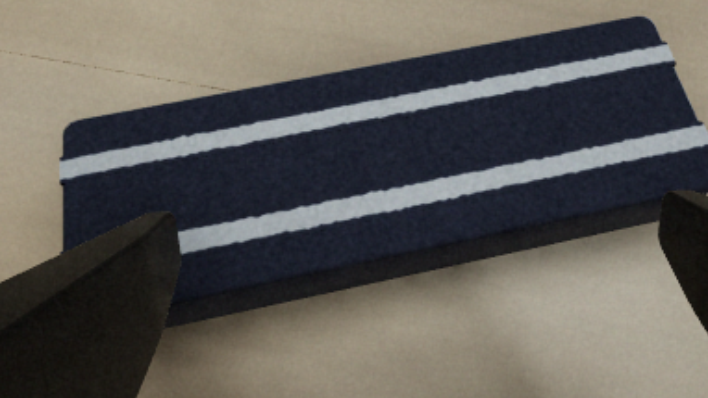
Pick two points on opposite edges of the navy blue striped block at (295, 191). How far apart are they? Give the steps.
True size ≈ 15.5 cm
Endpoints: (63, 235), (696, 116)
Size in the image = √((696 − 63)² + (235 − 116)²) = 644 px
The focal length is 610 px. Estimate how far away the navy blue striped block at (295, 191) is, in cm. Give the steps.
Distance = focal length × true size ÷ size in the image = 610 × 15.5 ÷ 644 = 14.7 cm
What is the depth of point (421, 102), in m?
0.155
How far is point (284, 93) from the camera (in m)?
0.156
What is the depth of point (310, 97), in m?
0.156
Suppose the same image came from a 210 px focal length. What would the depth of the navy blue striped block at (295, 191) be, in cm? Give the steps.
Distance = focal length × true size ÷ size in the image = 210 × 15.5 ÷ 644 = 5.1 cm
